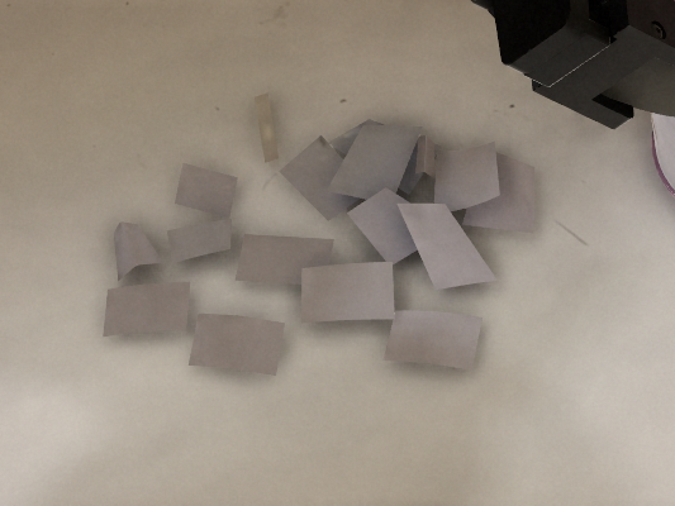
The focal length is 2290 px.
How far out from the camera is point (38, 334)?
30.32 inches

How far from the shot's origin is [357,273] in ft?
2.463

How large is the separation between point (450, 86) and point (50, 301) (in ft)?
0.511

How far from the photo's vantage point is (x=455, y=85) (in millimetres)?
792

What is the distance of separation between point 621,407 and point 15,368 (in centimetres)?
20.2

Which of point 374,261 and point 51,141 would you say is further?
point 51,141

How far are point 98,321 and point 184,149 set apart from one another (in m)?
0.072

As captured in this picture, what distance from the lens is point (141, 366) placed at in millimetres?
755

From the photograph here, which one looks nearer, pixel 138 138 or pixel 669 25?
pixel 669 25

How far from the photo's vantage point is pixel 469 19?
0.806 m

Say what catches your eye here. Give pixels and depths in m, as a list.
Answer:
- paper scrap (319, 162): 0.782 m

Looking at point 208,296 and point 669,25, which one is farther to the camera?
point 208,296

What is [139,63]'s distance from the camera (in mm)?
824

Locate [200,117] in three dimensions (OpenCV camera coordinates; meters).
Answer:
(-0.048, -0.048, 0.806)

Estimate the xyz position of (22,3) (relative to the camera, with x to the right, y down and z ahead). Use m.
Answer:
(-0.117, -0.093, 0.851)

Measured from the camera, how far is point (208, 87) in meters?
0.812

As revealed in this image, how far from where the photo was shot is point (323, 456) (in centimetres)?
72.4

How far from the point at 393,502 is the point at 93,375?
115 mm
